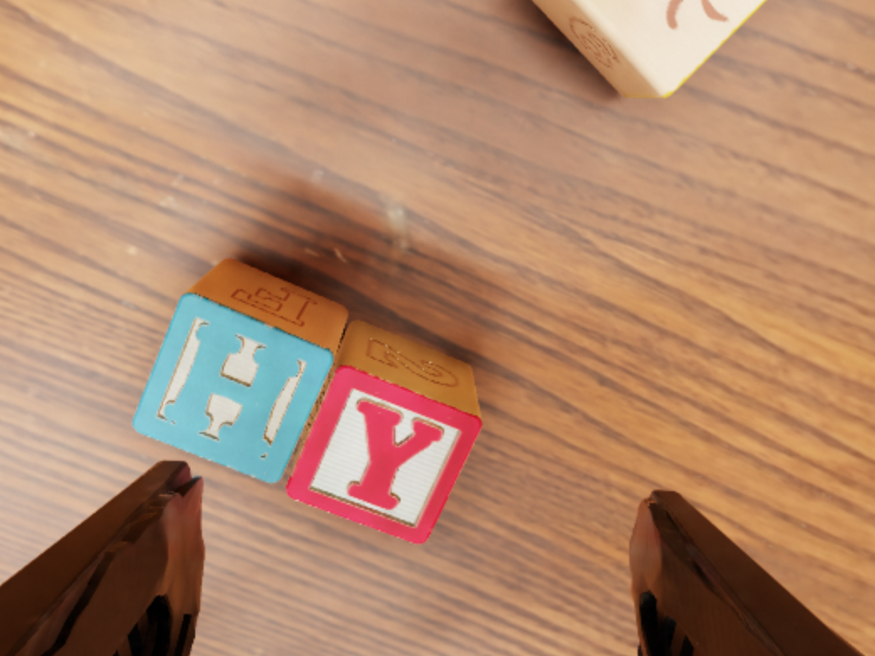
### For alignment with the blue topped block located at (265, 345), is a rightward move of the end effector required? (Y/N)
N

### What forward distance along the gripper's axis separates the fingertips from the blue topped block located at (265, 345)? Reply in plain English.
Approximately 4.5 centimeters.

### How much further along its pointing direction must the tool tip go to reach the level of the alphabet block located at (399, 394)? Reply in plain English.
Roughly 4.4 centimeters.

